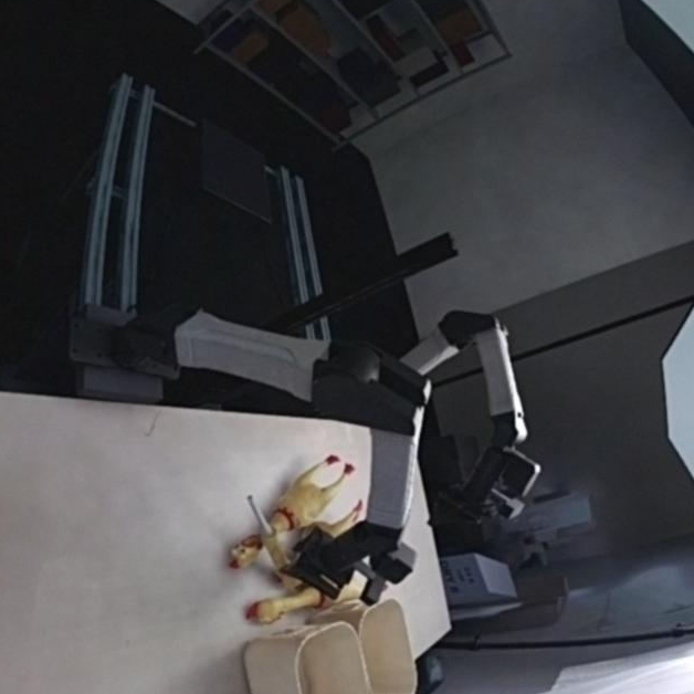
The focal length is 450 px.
The point at (321, 390) has a depth from the camera of 50.2 cm.
By my estimate, the yellow rubber chicken at pixel (288, 516) is 81.7 cm from the camera.
When the point at (259, 227) and the point at (129, 359) are compared by distance to the camera, the closer is the point at (129, 359).
The point at (50, 565) appears at a camera distance of 47.3 cm.
The point at (222, 172) appears at a camera distance of 103.5 cm.
The point at (288, 326) lies at roughly 83.7 cm from the camera.
Seen from the camera, the point at (384, 638) lies at a depth of 85.0 cm.
A straight line from the point at (50, 565) to the yellow rubber chicken at pixel (288, 516) would be 45.7 cm long.
